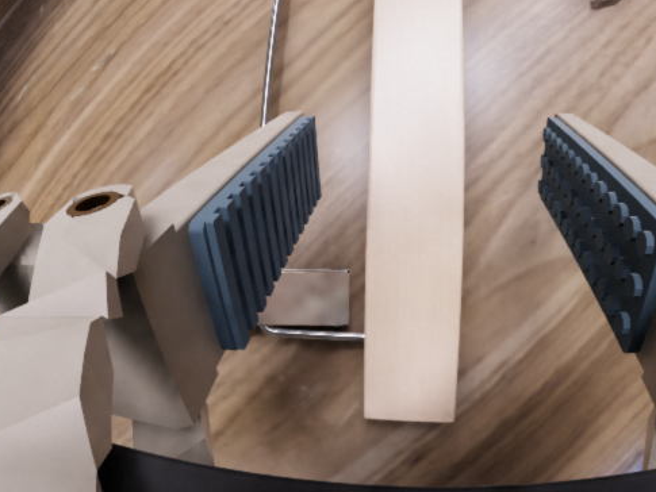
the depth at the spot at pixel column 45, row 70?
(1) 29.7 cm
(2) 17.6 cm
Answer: (2)
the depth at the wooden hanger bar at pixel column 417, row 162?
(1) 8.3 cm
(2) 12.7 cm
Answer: (2)
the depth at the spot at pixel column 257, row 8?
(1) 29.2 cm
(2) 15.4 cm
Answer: (2)
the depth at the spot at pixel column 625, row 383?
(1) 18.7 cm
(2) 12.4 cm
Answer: (2)
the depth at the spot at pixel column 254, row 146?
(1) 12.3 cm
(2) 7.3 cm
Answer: (2)
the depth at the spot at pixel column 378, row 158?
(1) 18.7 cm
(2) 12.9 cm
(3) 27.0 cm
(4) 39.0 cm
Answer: (2)
